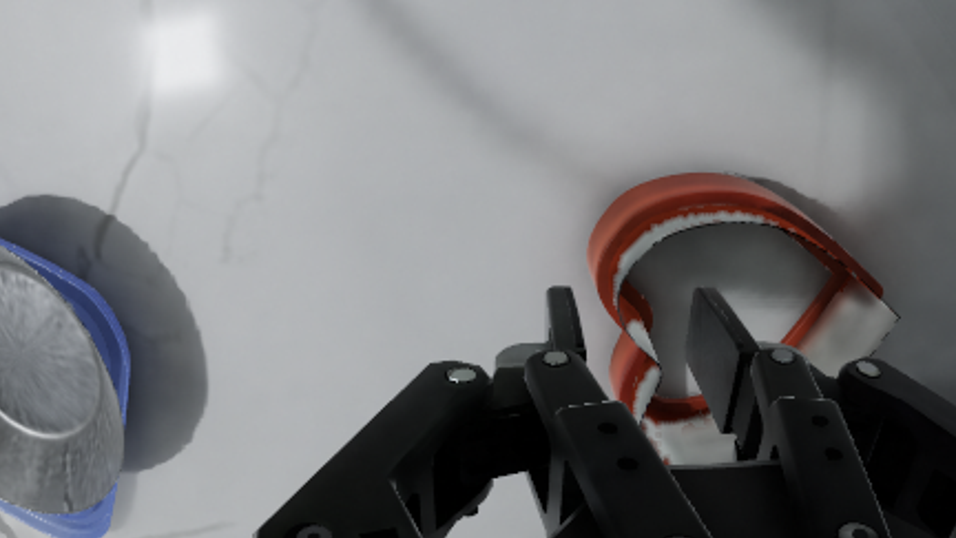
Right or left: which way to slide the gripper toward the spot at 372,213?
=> My answer: left.
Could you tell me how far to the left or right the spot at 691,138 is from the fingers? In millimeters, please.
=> 31 mm right or so.
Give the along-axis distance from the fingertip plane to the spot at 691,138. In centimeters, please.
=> Roughly 6.3 cm ahead of the tips.
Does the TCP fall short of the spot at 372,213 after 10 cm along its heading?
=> no
